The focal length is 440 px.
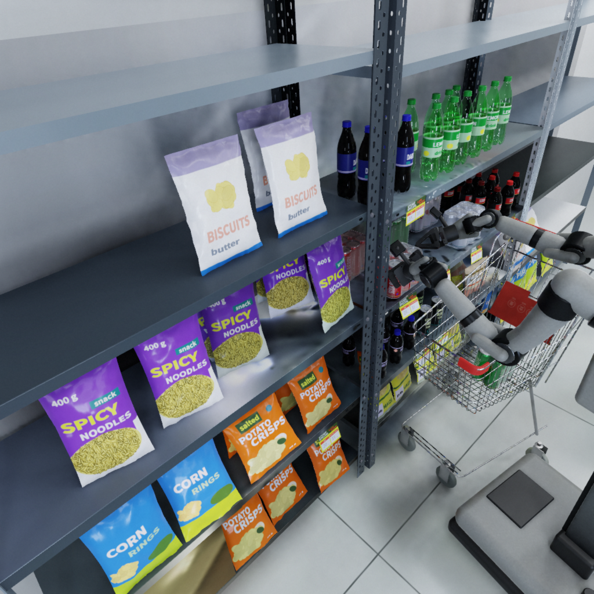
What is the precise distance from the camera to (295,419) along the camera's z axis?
163.6 centimetres

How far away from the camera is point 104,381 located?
97.4 cm

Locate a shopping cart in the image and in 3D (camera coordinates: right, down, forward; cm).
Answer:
(408,442), at (51.4, 67.3, 205.6)

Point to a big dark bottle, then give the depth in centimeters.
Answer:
(348, 165), 136.9 centimeters

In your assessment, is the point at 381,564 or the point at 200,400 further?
the point at 381,564

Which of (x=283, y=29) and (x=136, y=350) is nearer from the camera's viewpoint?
(x=136, y=350)

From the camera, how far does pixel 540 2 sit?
7.565ft

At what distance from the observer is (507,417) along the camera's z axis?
2.224 meters

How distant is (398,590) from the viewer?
1.627 metres

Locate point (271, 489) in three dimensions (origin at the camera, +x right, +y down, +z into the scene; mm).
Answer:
(-99, 740, 1709)

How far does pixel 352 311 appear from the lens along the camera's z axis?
1.511 metres

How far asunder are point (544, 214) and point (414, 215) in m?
2.049

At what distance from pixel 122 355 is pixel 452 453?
1.559 meters

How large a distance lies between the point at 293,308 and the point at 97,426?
2.460ft

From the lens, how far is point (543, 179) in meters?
2.423

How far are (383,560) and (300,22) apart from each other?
1904mm

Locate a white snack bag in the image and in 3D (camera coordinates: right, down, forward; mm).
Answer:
[224, 183], at (-160, -252, 987)

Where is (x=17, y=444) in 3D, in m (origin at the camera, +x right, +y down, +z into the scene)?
(-0.720, 0.378, 1.142)

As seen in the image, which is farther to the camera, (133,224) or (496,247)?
(496,247)

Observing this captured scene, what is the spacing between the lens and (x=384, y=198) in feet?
4.179
